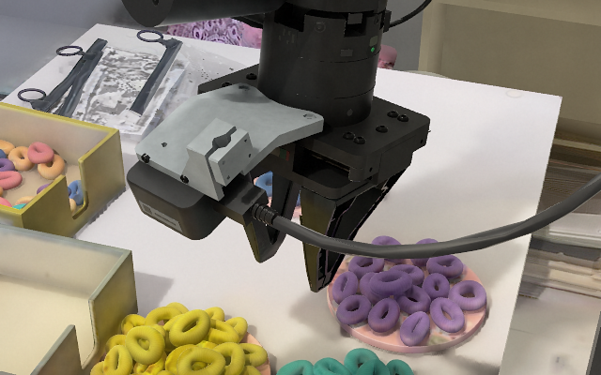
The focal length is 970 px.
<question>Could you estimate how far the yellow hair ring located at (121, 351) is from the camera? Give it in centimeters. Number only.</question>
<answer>53.4</answer>
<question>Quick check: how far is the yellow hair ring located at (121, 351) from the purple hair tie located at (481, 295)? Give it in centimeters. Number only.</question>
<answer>22.3</answer>
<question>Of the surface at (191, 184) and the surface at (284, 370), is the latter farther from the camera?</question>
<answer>yes</answer>
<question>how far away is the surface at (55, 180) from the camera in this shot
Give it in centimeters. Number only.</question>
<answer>64.1</answer>
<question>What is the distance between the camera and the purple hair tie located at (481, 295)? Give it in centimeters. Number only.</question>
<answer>60.0</answer>
